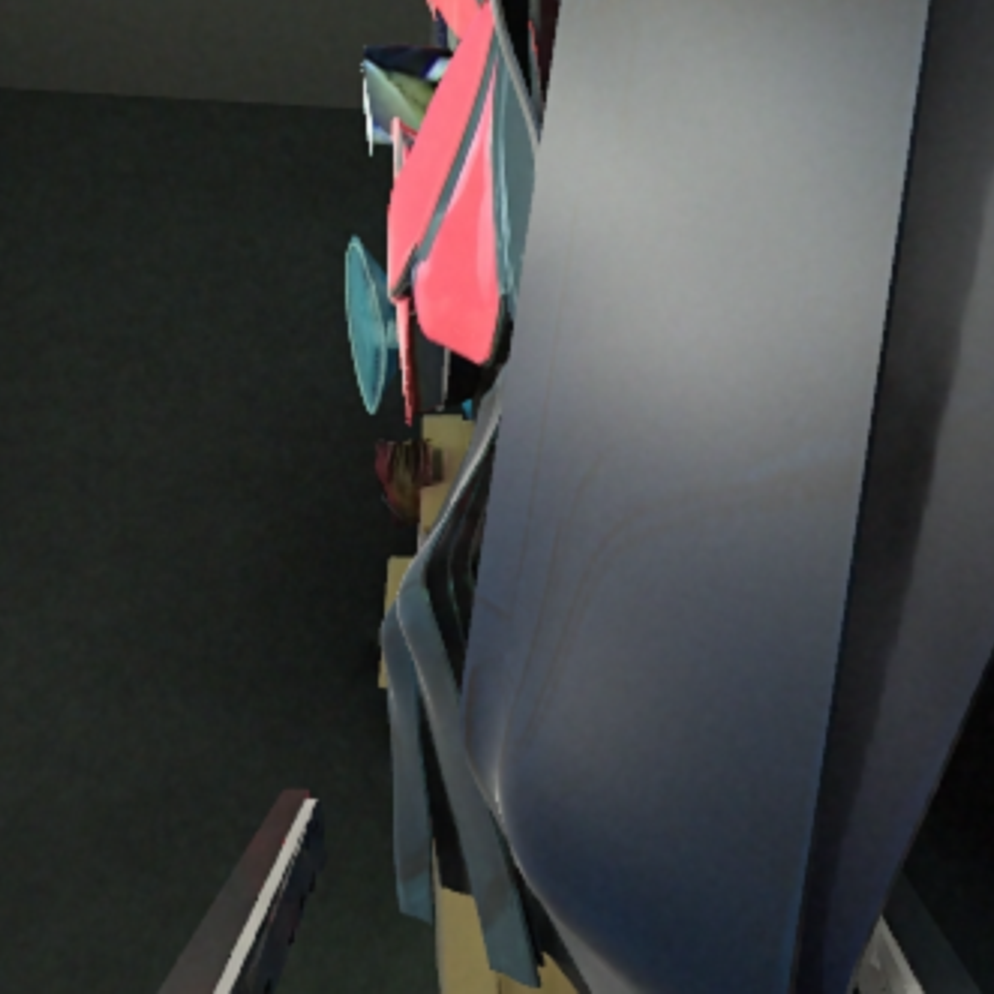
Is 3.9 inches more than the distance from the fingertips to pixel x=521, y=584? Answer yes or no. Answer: yes
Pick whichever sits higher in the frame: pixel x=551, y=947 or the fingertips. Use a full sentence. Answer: In the frame, the fingertips appear higher than pixel x=551, y=947.
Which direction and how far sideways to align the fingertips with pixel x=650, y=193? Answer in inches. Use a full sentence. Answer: The sideways correction needed to align the end effector with pixel x=650, y=193 is 0.5 inches to the right.
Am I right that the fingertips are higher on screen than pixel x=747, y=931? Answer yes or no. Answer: Yes.
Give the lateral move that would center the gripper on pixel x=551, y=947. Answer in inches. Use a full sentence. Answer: Centering the tool tip on pixel x=551, y=947 calls for a sideways translation of 0.2 inches to the left.
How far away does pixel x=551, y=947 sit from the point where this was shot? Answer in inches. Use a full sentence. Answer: The depth of pixel x=551, y=947 is 11.0 inches.
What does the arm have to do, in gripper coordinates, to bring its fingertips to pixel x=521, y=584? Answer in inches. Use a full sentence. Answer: In the end effector's own frame, reaching pixel x=521, y=584 takes a move of 0.4 inches to the left, 1.3 inches up and 1.2 inches forward.
